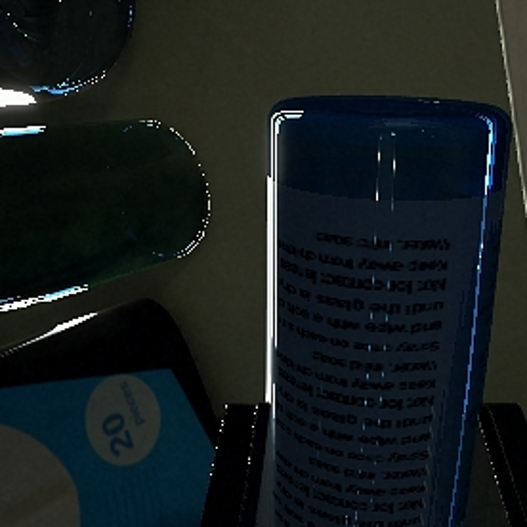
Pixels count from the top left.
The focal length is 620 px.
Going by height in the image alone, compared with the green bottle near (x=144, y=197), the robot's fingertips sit lower.
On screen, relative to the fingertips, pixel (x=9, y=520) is lower.
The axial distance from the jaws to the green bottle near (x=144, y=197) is 2.1 inches.
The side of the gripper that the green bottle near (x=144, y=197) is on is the left.
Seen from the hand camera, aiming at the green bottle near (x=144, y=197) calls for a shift up.
